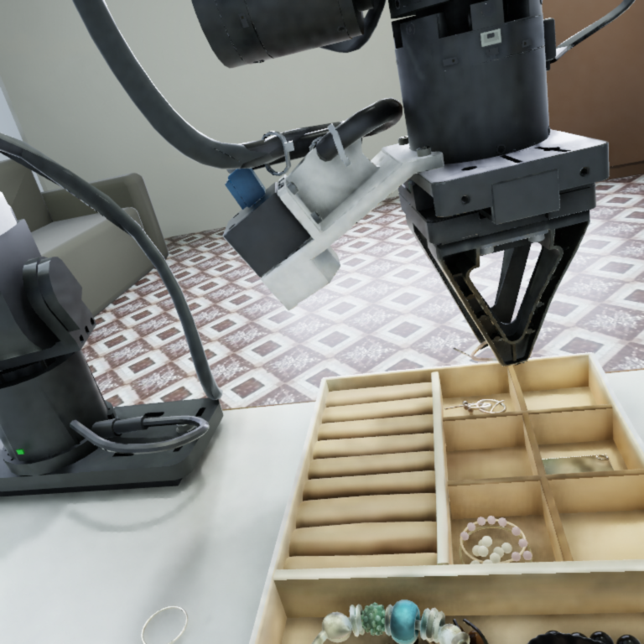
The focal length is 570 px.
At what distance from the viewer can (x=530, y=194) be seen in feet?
0.670

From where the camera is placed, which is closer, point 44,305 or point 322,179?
point 322,179

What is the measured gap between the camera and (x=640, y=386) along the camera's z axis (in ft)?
1.046

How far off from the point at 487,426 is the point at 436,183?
0.456 ft

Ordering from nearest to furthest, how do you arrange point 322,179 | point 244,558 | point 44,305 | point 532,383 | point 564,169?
point 564,169, point 322,179, point 244,558, point 44,305, point 532,383

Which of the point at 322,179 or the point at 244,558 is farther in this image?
the point at 244,558

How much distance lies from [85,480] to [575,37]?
1.098 feet

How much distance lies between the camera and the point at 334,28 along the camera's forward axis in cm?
22.1

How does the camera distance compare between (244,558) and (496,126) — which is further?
(244,558)

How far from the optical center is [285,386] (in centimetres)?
195.1

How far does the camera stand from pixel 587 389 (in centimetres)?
32.0

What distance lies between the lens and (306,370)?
6.650 feet

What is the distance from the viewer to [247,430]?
14.40 inches

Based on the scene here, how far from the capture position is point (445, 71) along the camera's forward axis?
0.695 ft

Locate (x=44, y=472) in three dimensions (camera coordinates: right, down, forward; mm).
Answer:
(-164, 89, 340)

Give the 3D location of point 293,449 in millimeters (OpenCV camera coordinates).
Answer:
(-16, 75, 337)

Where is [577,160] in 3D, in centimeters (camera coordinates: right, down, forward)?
(8.9, -5.7, 20.1)

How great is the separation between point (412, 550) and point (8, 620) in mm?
190

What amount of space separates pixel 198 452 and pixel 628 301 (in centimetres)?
198.5

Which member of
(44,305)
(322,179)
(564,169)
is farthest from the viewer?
(44,305)

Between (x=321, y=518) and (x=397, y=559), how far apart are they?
43 mm

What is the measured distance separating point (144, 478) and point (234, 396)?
1.665 meters

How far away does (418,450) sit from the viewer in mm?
283
